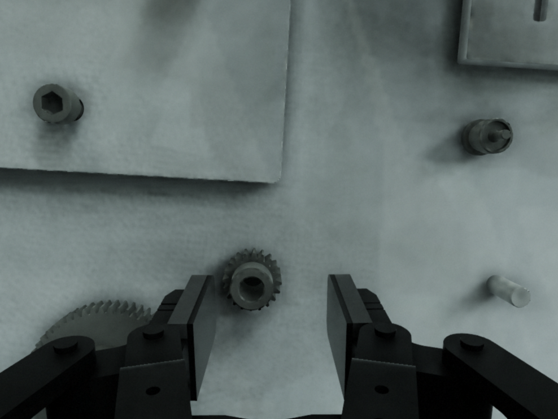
camera-to-spot at pixel (78, 234) distance:
183 mm
nearer item, the spot at pixel (306, 98) vs the spot at pixel (129, 350):
The spot at pixel (129, 350)
real distance the spot at pixel (143, 85) to the spot at pixel (527, 388):
143 mm
the spot at pixel (527, 388) camera depth:
91 mm
